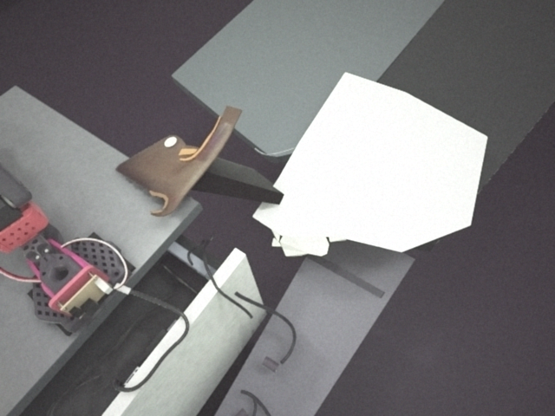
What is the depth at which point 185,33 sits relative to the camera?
6.122 feet

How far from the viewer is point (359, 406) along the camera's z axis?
100.8 cm

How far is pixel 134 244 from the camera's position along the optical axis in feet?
1.51

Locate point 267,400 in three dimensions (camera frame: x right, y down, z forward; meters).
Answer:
(-0.015, 0.281, 0.535)

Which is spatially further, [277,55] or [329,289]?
[277,55]

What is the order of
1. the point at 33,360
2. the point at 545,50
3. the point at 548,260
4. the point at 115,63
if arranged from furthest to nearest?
the point at 115,63
the point at 548,260
the point at 545,50
the point at 33,360

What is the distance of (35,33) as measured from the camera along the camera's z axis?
1.94 meters

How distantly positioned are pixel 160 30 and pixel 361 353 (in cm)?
177.8

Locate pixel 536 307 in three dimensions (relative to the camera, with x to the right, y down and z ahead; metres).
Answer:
(0.780, 0.299, 1.107)

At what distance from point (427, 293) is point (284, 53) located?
830 millimetres

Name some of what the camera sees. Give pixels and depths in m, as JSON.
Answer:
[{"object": "white paper", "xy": [310, 243], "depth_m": 0.543}]

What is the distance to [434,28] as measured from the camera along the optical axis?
809mm

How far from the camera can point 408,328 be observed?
43.32 inches

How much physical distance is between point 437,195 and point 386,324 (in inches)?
26.49

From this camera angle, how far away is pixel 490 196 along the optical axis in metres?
1.30

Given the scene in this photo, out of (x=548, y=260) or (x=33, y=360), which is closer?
(x=33, y=360)

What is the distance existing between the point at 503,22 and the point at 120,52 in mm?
1669

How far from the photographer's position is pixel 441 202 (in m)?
0.55
